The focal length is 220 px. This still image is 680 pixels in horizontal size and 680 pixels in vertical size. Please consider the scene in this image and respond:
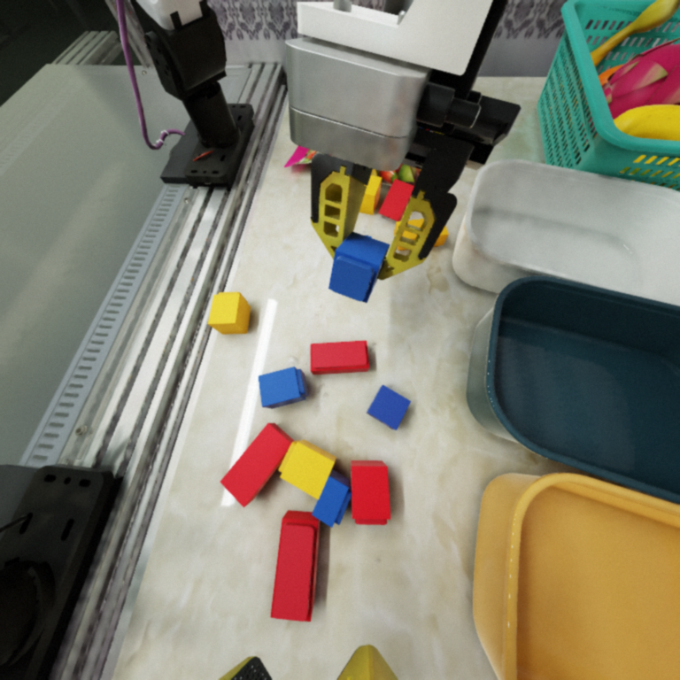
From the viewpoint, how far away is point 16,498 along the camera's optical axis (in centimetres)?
21.3

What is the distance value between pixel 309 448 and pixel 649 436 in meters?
0.334

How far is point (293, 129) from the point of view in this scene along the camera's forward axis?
7.6 cm

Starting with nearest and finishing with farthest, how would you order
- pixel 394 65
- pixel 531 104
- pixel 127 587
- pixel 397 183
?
pixel 394 65 → pixel 127 587 → pixel 397 183 → pixel 531 104

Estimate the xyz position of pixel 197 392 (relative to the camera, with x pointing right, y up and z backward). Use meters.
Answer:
(-0.175, -0.065, -0.273)

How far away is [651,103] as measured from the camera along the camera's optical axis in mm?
283

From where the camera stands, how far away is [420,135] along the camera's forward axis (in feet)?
0.356

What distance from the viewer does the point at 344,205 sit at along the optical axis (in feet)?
0.465

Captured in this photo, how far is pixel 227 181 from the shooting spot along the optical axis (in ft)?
1.210

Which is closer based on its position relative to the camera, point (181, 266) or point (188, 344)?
point (188, 344)

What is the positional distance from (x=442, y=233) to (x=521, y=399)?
21.9cm

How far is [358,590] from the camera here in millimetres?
191

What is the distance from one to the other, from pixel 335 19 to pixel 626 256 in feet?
1.459

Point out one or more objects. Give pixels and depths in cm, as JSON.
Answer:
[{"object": "teal basket", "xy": [616, 148], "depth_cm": 23.4}, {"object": "small blue toy brick", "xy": [387, 401], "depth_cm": 22.1}, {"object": "red toy brick", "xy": [295, 594], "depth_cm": 17.3}]

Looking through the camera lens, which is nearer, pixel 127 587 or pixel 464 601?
pixel 464 601

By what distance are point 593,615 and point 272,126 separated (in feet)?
2.614

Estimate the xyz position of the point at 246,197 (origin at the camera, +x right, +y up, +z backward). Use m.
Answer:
(-0.163, 0.248, -0.388)

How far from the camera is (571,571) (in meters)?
0.187
